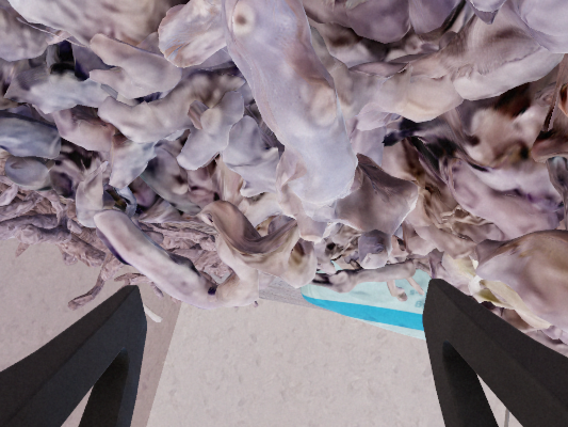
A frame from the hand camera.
distance from camera to the arched root @ (157, 263): 54.9 centimetres
the spot at (106, 272) distance to camera: 136.0 centimetres
d(the spot at (102, 65), the arched root @ (157, 263)): 21.9 centimetres
the spot at (106, 272)–the spot at (117, 423) distance: 135.1 centimetres
